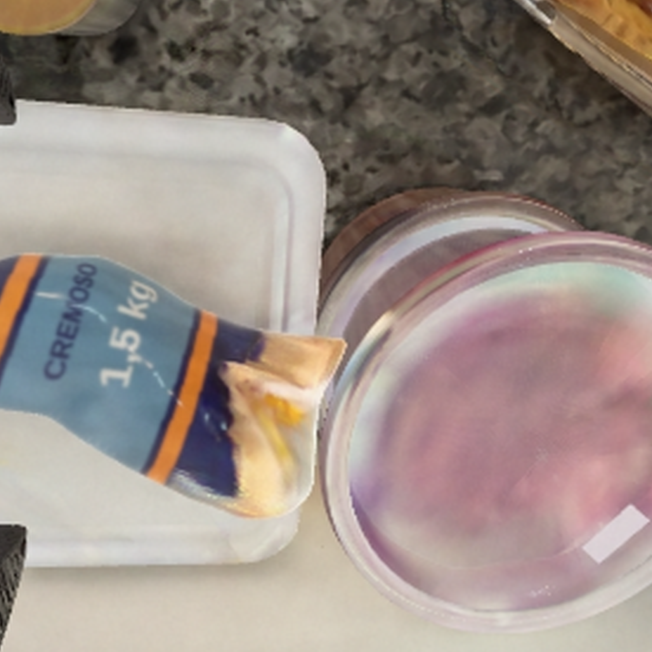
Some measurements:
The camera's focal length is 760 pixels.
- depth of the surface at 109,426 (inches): 8.8
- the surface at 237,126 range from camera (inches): 10.1
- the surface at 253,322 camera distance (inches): 11.0
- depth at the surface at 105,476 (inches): 11.5
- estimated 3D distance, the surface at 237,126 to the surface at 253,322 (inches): 2.7
